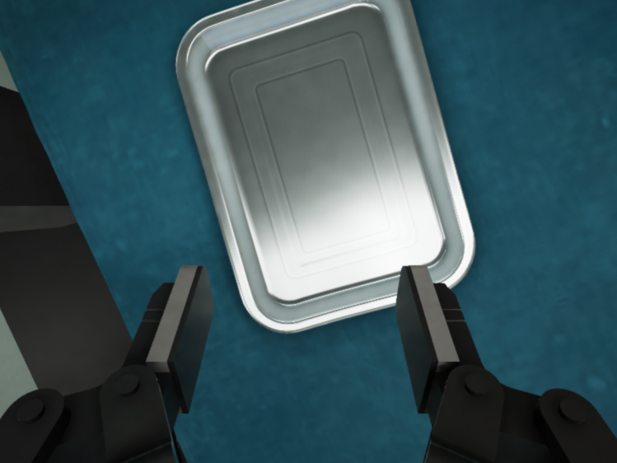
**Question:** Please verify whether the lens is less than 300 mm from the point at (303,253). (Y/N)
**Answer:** N

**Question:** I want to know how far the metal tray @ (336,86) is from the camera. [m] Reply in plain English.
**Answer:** The range from the camera to the metal tray @ (336,86) is 0.356 m.

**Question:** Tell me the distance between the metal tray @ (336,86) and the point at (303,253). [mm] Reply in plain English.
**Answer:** As the crow flies, the metal tray @ (336,86) to the point at (303,253) is 138 mm.

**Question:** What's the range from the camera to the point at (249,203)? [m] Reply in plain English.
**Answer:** From the viewpoint of this photo, the point at (249,203) is 0.367 m away.

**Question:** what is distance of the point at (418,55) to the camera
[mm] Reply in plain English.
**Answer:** The point at (418,55) has a depth from the camera of 334 mm.

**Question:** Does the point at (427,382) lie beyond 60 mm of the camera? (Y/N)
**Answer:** Y

